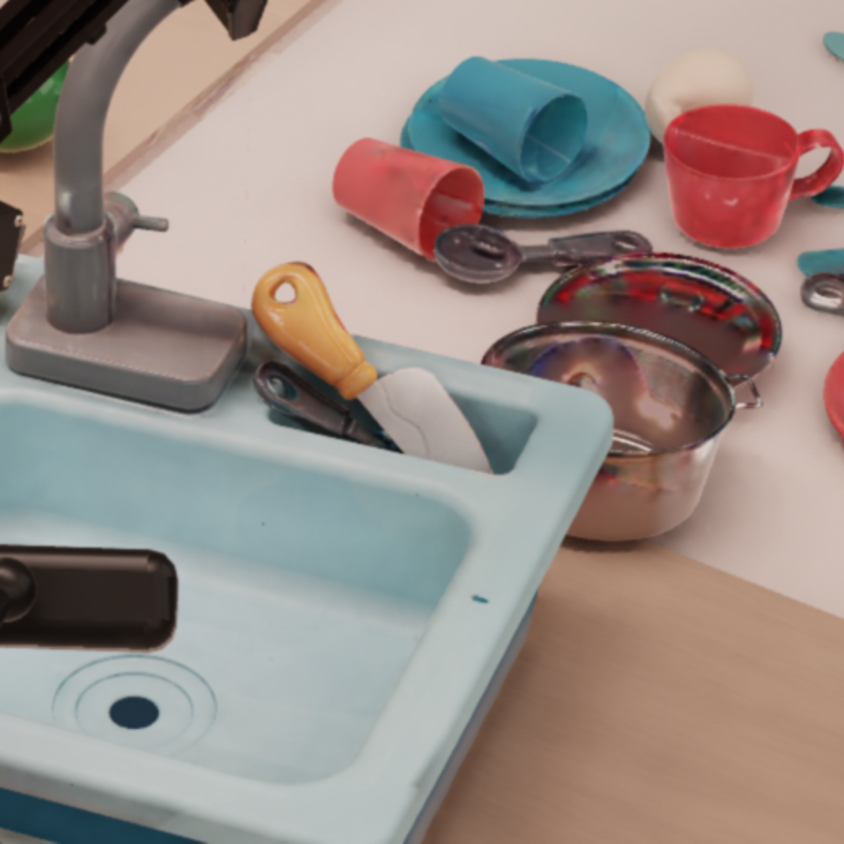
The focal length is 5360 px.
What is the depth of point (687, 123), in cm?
227.4
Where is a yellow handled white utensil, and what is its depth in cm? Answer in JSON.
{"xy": [428, 402], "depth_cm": 198.5}
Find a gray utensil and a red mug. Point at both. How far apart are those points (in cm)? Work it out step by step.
Gray utensil: at (470, 251), depth ~ 225.1 cm
Red mug: at (736, 203), depth ~ 223.8 cm
Difference across the image ~ 11.2 cm
Depth difference = 225.1 - 223.8 = 1.3 cm
Distance = sqrt(difference across the image**2 + depth difference**2) = sqrt(11.2**2 + 1.3**2) = 11.3 cm
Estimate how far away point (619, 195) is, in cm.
229.4
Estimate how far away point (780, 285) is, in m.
2.242
